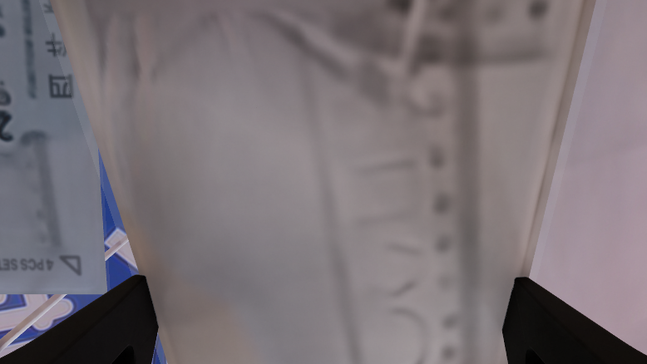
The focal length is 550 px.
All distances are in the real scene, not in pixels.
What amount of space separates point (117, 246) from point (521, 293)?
27.5 cm

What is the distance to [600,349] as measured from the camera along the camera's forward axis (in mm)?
80

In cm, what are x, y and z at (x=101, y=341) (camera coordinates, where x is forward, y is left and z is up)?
(9.1, 3.7, -2.7)

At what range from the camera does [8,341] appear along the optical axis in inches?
8.49

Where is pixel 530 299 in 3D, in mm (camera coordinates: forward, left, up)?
(102, -38, -22)

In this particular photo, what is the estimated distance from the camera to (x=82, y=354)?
0.279 ft

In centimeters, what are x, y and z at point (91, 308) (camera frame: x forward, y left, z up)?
(9.5, 4.0, -2.2)

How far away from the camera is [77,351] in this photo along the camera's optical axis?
3.29 inches

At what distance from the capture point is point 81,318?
9.1cm

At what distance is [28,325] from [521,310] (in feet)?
0.678

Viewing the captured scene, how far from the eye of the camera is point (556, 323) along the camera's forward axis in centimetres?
9.0

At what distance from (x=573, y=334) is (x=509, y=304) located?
2.9cm

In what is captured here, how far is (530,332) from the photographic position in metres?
0.101

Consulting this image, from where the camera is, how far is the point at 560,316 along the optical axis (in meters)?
0.092

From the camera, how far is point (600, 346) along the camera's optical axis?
81 mm

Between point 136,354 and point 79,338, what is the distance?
0.079 ft
